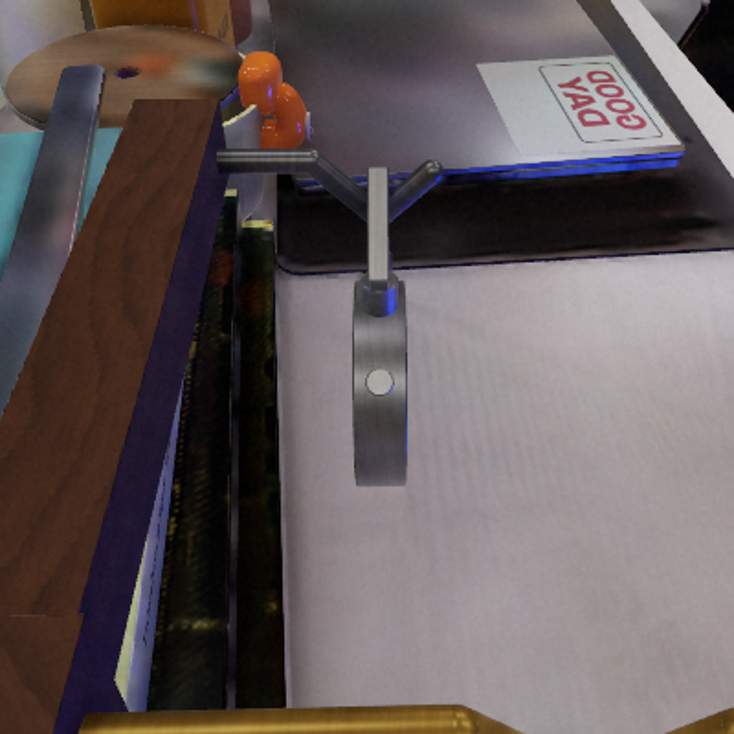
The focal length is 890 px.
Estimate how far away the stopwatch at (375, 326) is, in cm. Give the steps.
Actual span ≈ 1.0 cm
Opposite edges: (352, 326), (407, 326)
Apparent span = 407 - 352 = 55 px
Distance from the camera = focal length × actual span / apparent span = 890 × 1.0 / 55 = 16.2 cm
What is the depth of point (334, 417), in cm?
39.8
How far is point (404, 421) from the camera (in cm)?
16.3
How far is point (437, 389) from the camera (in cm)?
41.1
